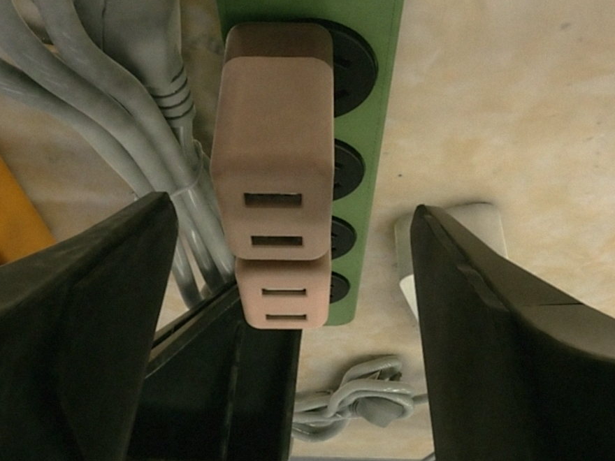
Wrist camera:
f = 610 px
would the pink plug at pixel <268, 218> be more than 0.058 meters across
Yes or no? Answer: No
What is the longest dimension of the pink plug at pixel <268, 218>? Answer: around 0.058 meters
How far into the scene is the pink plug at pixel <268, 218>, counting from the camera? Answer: Roughly 0.138 meters.
